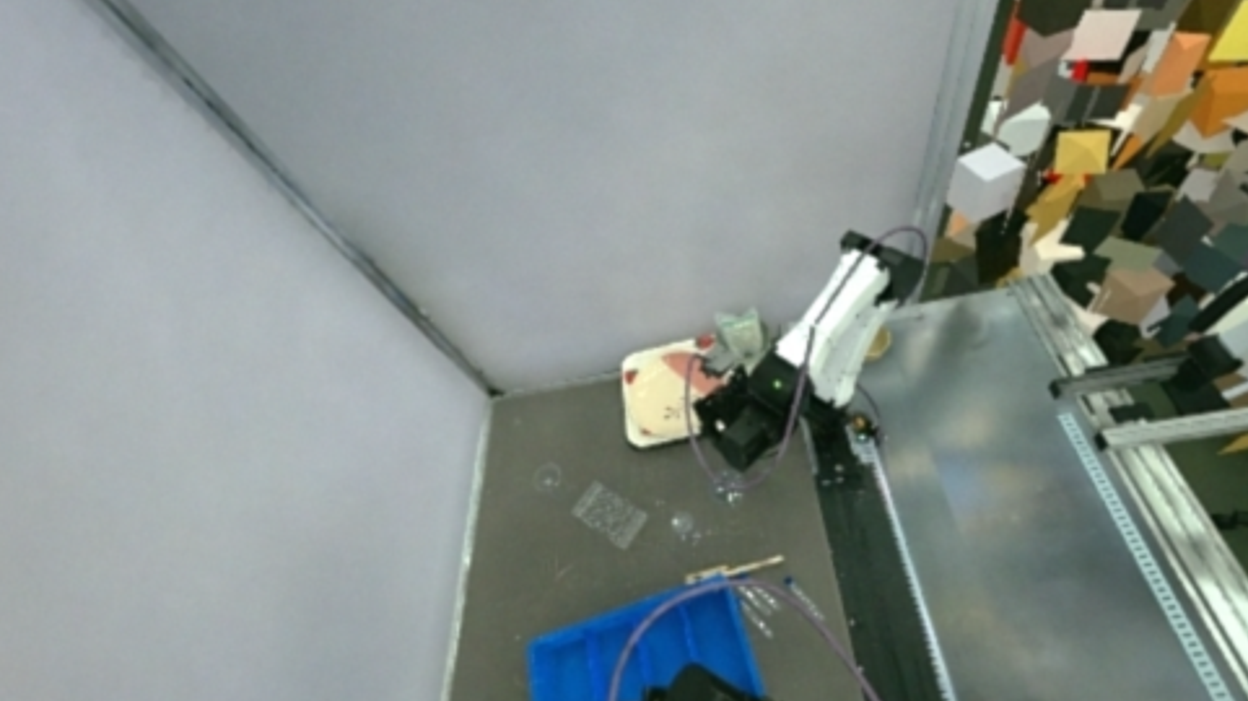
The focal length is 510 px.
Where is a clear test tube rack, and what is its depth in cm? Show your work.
Pixel: (595, 494)
Edge pixels: (583, 495), (635, 532)
Size in the image = √((635 - 583)² + (532 - 495)²) = 64 px
True size ≈ 13.2 cm
Distance from the camera = focal length · true size / size in the image = 510 · 13.2 / 64 = 105.2 cm
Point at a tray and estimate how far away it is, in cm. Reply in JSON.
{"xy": [696, 344], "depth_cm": 118.9}
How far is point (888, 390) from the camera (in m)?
1.049
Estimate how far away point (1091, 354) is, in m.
1.015
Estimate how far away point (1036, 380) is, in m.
1.002
